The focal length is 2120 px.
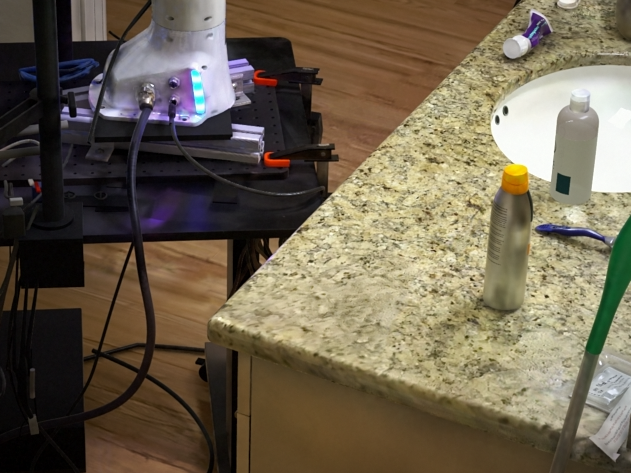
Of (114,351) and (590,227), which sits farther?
(114,351)

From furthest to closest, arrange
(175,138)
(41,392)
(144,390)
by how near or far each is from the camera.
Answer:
1. (144,390)
2. (41,392)
3. (175,138)

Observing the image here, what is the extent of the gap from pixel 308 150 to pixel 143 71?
27.0 cm

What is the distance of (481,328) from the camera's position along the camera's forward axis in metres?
2.63

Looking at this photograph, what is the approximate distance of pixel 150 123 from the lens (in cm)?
315.0

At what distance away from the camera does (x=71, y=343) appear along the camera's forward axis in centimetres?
374.7

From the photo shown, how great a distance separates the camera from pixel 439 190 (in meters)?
2.91

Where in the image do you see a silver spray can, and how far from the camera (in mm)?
(505, 261), 2625 mm

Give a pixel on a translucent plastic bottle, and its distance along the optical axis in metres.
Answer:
[573,183], 2.865 metres

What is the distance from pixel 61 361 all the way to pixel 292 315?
1139 mm

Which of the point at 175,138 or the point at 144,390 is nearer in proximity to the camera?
the point at 175,138

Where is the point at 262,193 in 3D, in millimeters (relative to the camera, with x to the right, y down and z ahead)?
(-76, -61, 3049)

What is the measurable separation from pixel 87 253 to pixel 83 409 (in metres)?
0.74

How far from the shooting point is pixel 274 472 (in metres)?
2.75

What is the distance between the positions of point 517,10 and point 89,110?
711mm

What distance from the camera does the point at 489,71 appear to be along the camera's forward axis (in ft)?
10.52

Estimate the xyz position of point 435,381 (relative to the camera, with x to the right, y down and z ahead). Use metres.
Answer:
(0.143, 0.174, 2.536)

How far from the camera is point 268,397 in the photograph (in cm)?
269.4

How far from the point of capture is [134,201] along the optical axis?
118.37 inches
